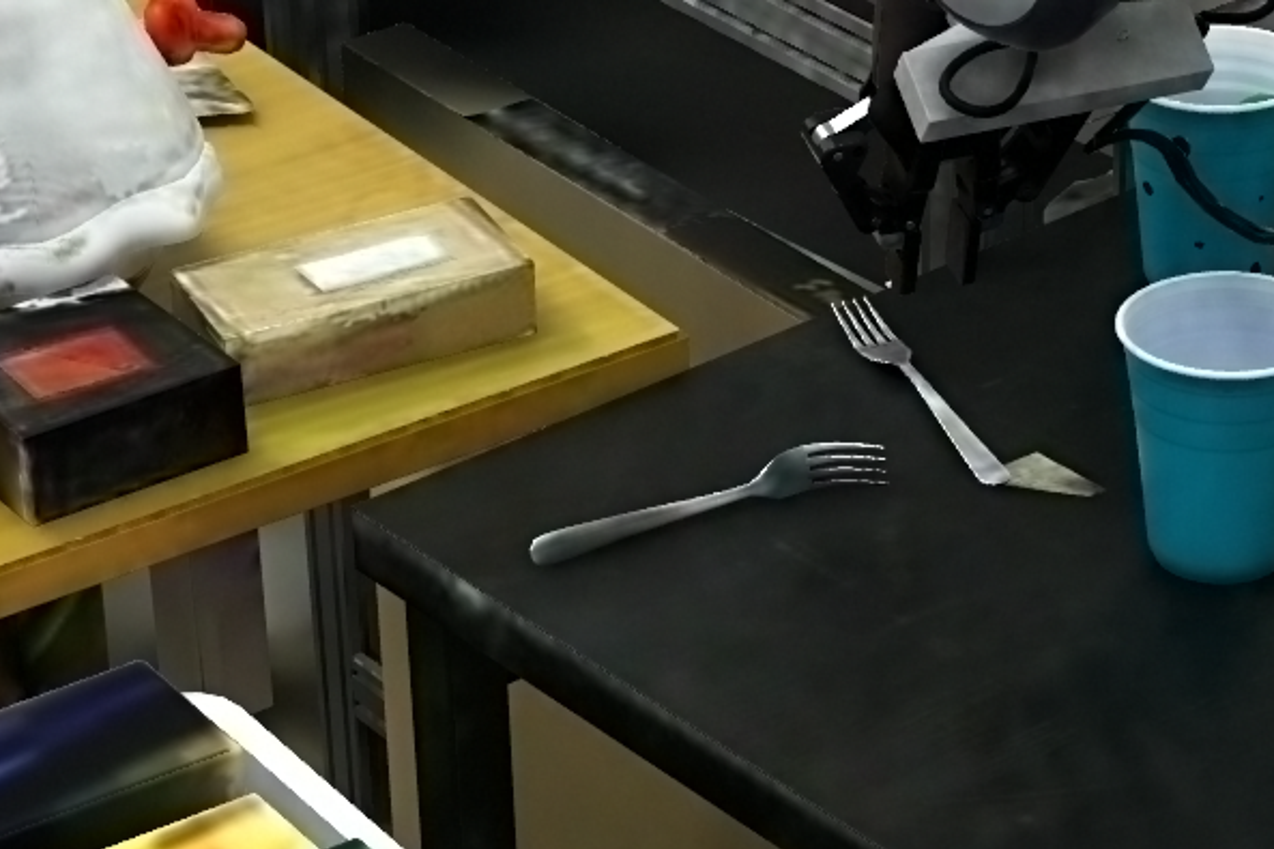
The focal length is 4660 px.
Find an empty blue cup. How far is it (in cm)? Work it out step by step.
Position in the image: (1202, 379)
Edge pixels: (1171, 573), (1240, 273)
Size in the image = sqrt((1240 - 1171)**2 + (573 - 273)**2) = 308 px
True size ~ 13.6 cm
Depth = focal length * true size / size in the image = 4660 * 13.6 / 308 = 205.8 cm
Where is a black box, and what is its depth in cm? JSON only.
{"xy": [76, 471], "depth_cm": 213.1}
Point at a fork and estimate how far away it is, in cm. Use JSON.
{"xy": [959, 435], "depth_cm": 218.3}
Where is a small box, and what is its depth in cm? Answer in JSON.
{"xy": [422, 295], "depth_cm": 222.5}
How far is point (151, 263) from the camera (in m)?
2.28
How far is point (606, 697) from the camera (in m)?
2.04
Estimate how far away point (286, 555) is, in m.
3.60
